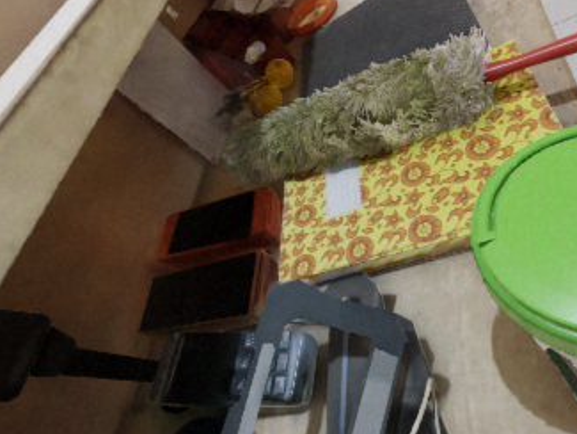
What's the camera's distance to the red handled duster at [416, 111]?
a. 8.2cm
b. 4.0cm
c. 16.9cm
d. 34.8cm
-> d
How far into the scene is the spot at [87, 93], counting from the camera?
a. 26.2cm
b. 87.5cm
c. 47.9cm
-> a
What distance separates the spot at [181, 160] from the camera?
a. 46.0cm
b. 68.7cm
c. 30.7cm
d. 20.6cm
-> b
